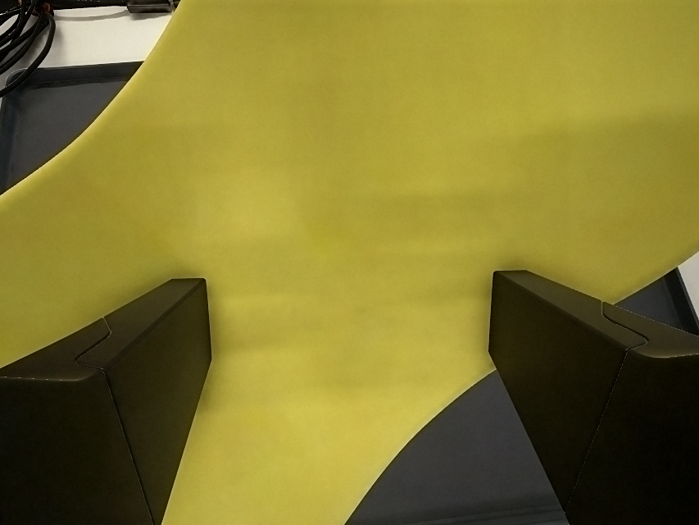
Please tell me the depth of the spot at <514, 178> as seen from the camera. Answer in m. 0.09 metres.
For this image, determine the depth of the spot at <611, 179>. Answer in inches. 4 inches.
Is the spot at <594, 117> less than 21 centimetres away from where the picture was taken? Yes.
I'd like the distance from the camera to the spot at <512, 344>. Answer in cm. 9 centimetres.
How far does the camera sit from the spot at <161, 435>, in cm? 8 centimetres.
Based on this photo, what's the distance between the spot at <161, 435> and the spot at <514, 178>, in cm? 8 centimetres.
